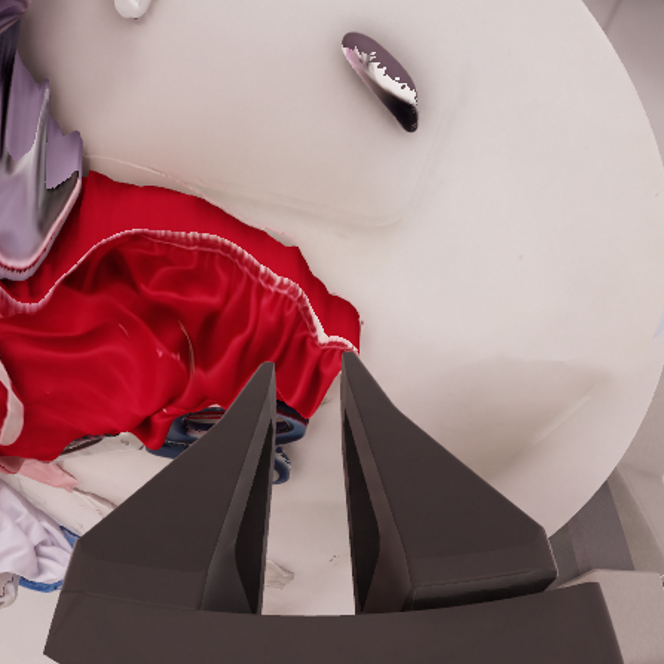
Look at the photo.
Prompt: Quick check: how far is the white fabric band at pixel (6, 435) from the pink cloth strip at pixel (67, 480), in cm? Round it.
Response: About 15 centimetres

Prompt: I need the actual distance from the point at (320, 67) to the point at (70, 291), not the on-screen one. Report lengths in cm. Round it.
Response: About 15 centimetres

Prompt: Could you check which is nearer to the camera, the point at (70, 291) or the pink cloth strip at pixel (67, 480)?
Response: The point at (70, 291)

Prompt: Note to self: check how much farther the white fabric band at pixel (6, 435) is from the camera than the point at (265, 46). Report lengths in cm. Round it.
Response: About 8 centimetres

